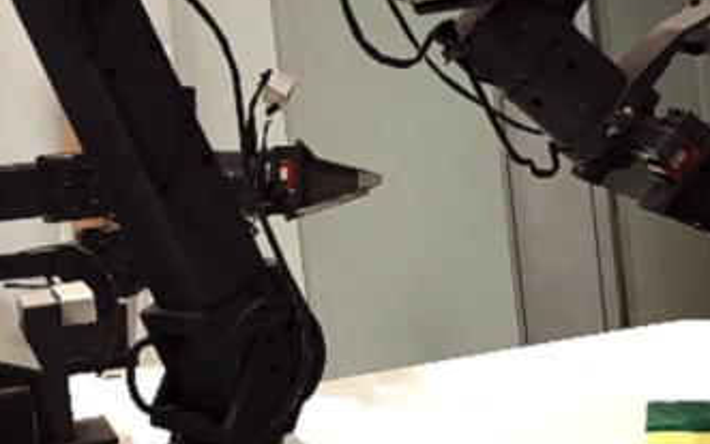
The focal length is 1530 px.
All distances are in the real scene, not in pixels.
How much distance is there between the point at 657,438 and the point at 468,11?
30.4 centimetres

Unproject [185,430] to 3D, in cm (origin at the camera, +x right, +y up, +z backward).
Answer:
(-8.5, -10.5, -77.0)

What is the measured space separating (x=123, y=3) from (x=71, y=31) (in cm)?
3.0

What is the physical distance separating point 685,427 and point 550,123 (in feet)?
0.765

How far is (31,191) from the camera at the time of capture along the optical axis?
52.08 inches

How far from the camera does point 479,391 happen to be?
129.0 cm

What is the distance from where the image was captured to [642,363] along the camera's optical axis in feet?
4.345

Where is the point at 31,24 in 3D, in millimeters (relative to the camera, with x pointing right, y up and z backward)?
(-151, 92, -720)

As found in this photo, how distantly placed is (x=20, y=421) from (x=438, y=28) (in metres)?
0.329

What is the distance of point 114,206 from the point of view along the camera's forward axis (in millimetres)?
752

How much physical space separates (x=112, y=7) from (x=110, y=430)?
421mm

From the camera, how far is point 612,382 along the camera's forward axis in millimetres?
1263

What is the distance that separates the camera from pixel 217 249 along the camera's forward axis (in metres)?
0.747

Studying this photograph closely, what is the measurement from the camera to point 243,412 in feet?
2.423

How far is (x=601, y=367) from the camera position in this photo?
1.327 metres

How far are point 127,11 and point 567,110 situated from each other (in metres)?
0.279

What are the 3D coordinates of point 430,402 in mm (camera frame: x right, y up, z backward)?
(62, -150, -1272)

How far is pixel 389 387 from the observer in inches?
53.17
